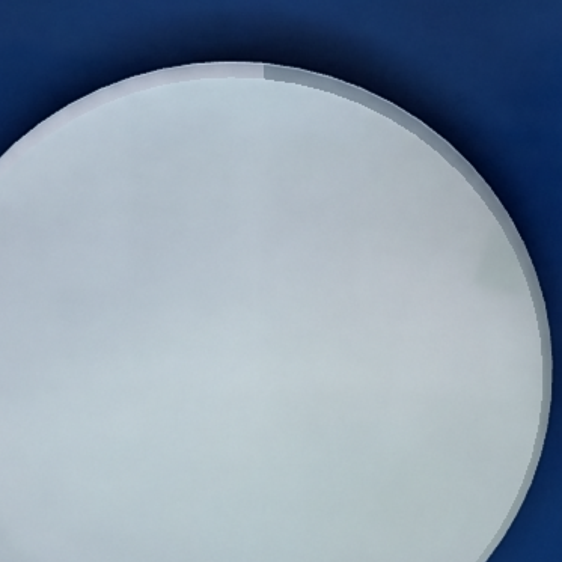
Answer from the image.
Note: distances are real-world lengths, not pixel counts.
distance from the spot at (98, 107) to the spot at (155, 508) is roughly 0.050 metres
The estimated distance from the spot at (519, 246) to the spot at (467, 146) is 0.017 metres.
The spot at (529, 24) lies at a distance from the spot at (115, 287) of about 0.063 metres.
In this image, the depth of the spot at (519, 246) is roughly 0.093 metres.
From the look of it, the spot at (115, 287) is 0.090 metres from the camera.
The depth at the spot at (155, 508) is 0.095 metres.
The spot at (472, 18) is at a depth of 0.101 metres.
